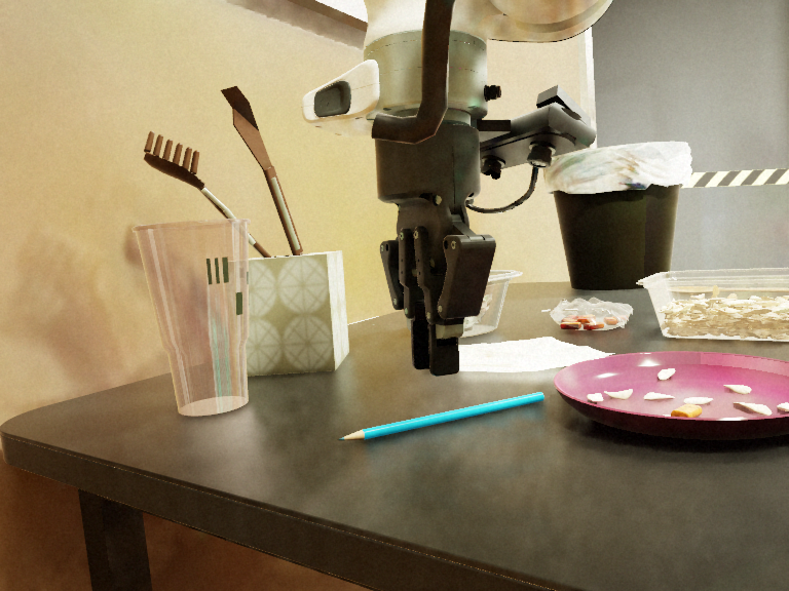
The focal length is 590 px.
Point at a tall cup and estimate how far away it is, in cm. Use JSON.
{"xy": [208, 306], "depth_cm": 49.9}
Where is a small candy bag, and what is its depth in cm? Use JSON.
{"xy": [580, 312], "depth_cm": 74.9}
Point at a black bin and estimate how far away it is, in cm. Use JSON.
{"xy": [621, 242], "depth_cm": 115.2}
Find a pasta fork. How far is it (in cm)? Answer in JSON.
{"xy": [161, 166], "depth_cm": 61.5}
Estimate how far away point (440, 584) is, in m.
0.270
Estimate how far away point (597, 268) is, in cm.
118.6
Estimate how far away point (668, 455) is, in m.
0.353
